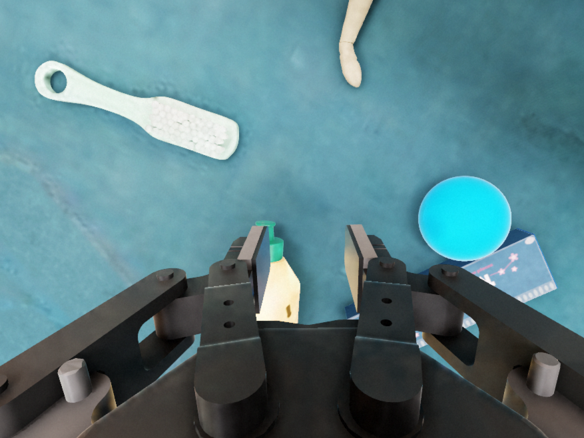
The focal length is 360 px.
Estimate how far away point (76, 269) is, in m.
0.313
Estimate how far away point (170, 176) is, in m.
0.297
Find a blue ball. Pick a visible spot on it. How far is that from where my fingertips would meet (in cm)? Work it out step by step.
Where the fingertips would meet: pixel (307, 251), depth: about 15.6 cm
Blue ball: pixel (473, 233), depth: about 23.6 cm
Forward = object depth - fingertip depth = 23.6 - 15.6 = 8.0 cm
Right of the fingertips: about 11.0 cm
Down from the fingertips: about -0.4 cm
Straight-line distance = sqrt(forward^2 + right^2 + down^2) = sqrt(8.0^2 + 11.0^2 + (-0.4)^2) = 13.6 cm
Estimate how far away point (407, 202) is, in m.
0.296
